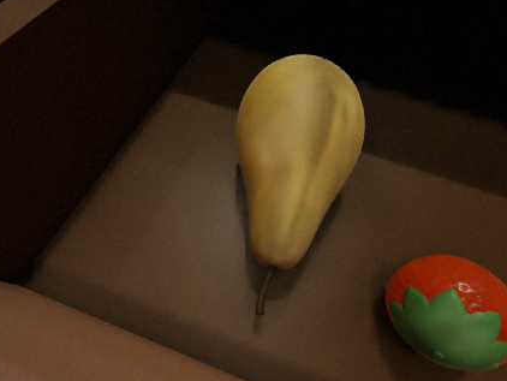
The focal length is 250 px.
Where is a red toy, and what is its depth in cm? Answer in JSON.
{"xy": [427, 297], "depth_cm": 9.1}
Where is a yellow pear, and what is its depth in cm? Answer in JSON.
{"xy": [316, 97], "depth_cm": 9.6}
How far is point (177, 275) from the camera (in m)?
0.122
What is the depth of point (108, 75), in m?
0.124
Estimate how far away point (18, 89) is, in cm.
9.0
